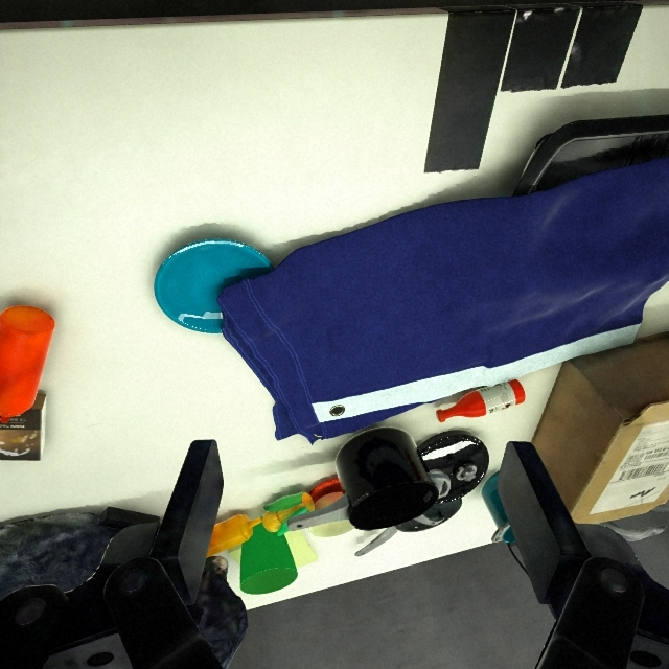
**distance from camera to the blue cloth at pixel (313, 315)? In millimetres, please.**
427

**How much distance lies between the yellow-orange bottle at pixel (228, 539) and the black saucepan at pixel (389, 498), point to point? In millimetres, please.**
220

**depth check: the surface at (113, 439) vs the yellow-orange bottle at pixel (228, 539), which is farther**
yellow-orange bottle at pixel (228, 539)

**Can you estimate how far the blue cloth at pixel (313, 315) is from the surface at (503, 641)? In millimetres, please.**
1002

